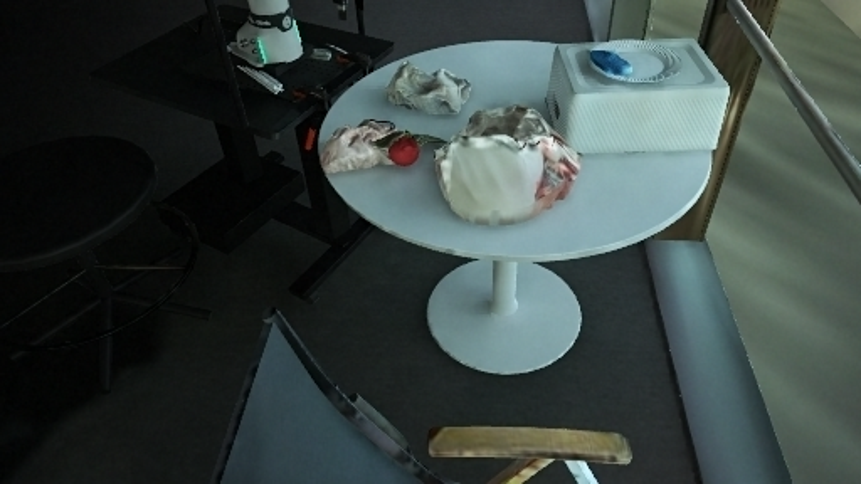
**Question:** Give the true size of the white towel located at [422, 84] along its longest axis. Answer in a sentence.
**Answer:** Measured along its longest side, the white towel located at [422, 84] is about 0.22 m.

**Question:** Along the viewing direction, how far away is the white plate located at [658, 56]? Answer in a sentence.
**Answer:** From the viewpoint of this photo, the white plate located at [658, 56] is 1.56 m away.

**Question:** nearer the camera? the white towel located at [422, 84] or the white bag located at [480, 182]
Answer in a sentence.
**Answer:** In this photo, of the white towel located at [422, 84] and the white bag located at [480, 182], the one closer to the camera is the white bag.

